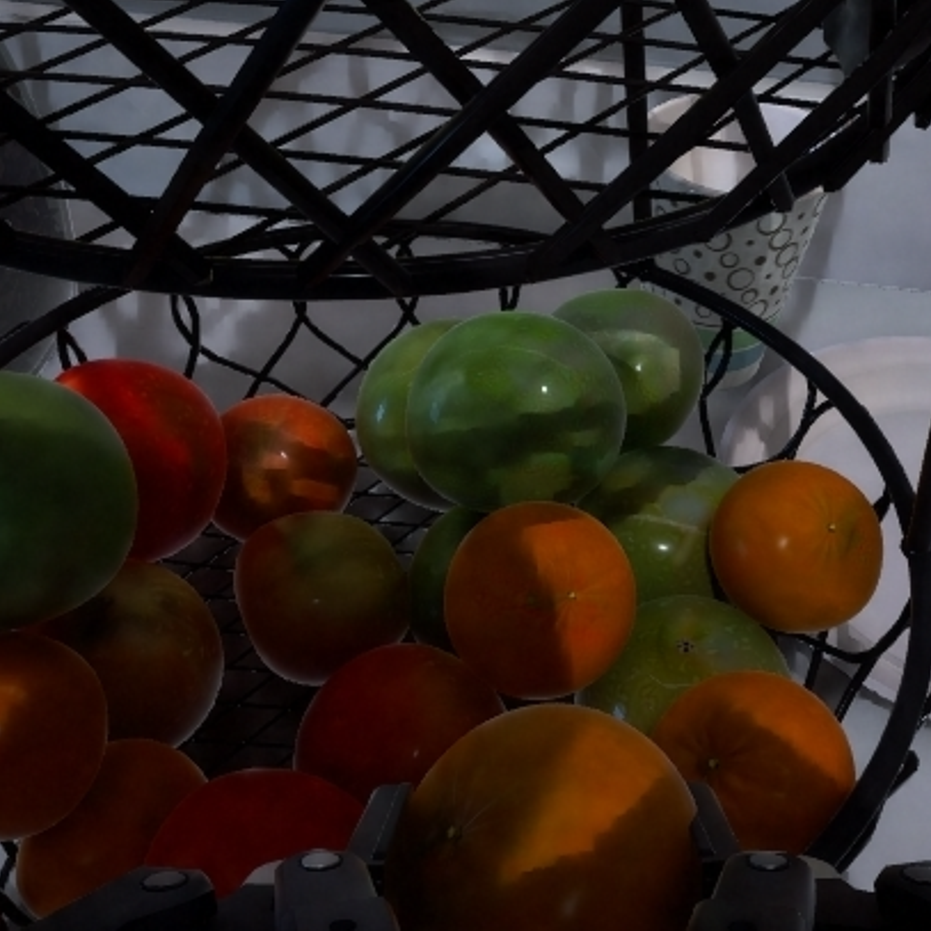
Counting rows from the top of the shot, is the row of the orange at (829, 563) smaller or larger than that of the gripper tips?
smaller

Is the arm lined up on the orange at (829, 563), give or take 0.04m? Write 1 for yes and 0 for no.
0

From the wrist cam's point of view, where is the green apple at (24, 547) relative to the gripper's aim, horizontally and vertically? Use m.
0.130m to the left, 0.042m up

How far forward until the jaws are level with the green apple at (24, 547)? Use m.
0.087m

